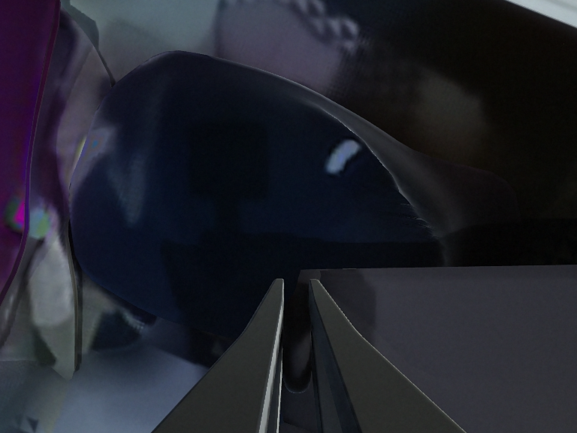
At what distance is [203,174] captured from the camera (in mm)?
151

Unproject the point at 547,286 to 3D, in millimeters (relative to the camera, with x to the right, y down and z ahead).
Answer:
(105, 28, 102)

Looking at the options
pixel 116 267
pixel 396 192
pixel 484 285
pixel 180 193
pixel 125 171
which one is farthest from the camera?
pixel 116 267

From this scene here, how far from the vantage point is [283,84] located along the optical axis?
18.4 cm

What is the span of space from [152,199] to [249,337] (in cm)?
14.4

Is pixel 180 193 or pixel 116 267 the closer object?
pixel 180 193

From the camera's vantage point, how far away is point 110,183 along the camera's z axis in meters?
0.186

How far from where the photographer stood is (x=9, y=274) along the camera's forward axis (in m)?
0.174

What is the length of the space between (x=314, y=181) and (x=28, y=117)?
0.194 meters

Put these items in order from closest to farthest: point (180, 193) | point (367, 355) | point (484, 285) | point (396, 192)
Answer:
point (367, 355) → point (484, 285) → point (396, 192) → point (180, 193)

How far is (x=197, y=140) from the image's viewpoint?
15.3 cm

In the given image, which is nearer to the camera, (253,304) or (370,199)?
(370,199)

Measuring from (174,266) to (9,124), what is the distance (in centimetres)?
13.6

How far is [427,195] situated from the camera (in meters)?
0.160

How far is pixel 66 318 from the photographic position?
0.715 ft

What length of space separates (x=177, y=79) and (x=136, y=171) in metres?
0.072

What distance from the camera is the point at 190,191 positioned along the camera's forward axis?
155mm

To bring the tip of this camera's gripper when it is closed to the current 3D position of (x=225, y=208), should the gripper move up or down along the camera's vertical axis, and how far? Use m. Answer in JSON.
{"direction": "up", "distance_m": 0.033}

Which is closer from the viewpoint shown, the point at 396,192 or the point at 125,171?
the point at 396,192

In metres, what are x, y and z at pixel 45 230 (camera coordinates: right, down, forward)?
(-0.205, 0.012, 0.212)

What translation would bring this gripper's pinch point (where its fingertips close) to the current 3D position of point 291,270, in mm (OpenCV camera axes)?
(-1, 6, 65)

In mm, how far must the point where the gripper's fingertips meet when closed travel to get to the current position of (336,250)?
61

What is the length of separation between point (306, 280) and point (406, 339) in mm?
51

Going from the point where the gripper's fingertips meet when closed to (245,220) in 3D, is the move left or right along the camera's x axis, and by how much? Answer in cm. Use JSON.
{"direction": "left", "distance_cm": 2.8}

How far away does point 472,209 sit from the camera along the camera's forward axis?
7.40 inches

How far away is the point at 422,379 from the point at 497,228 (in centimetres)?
15.3

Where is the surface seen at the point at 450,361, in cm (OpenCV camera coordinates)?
(6.8, 6.1, 10.6)
